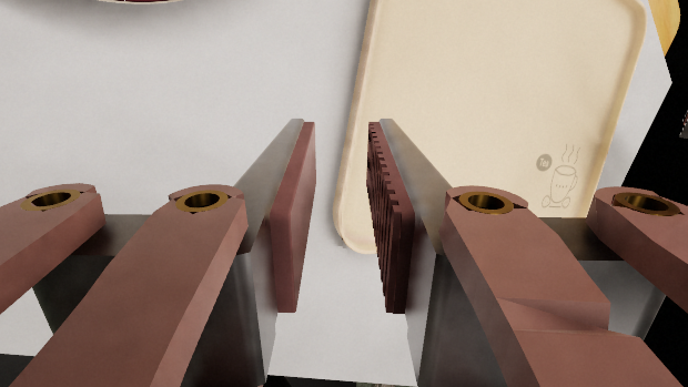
Which sits further from the lens, the spot at pixel 355,195 or the spot at pixel 660,38?
the spot at pixel 660,38
Which is closer: the spot at pixel 527,382, the spot at pixel 548,141?
the spot at pixel 527,382
Would you say the spot at pixel 195,380 is behind the spot at pixel 543,200, depth-wise, from the camera's view? Return a boolean.
false
Camera-to-spot at pixel 681,180 range (centimetres)?
110.3 cm
